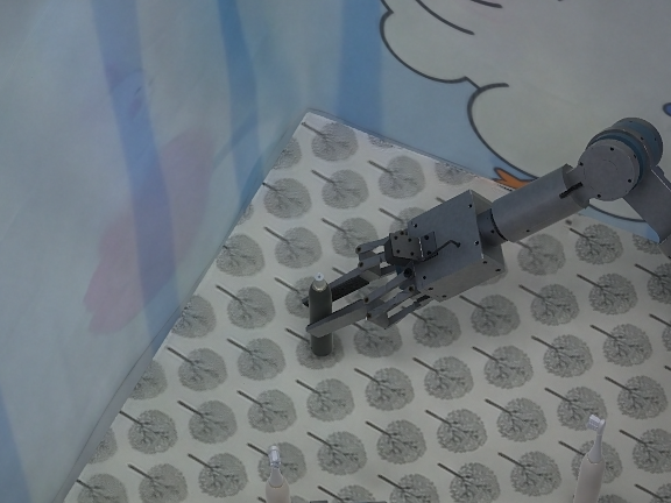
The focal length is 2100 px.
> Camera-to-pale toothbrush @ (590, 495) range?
2.09 m
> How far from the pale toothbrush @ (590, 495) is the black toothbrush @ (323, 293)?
0.33 m
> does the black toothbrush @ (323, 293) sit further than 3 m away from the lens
no
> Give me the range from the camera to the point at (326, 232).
2.34 m
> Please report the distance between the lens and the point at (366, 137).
2.40 m
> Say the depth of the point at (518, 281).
2.30 m
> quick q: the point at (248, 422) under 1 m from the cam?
no
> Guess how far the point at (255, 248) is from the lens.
2.33 m
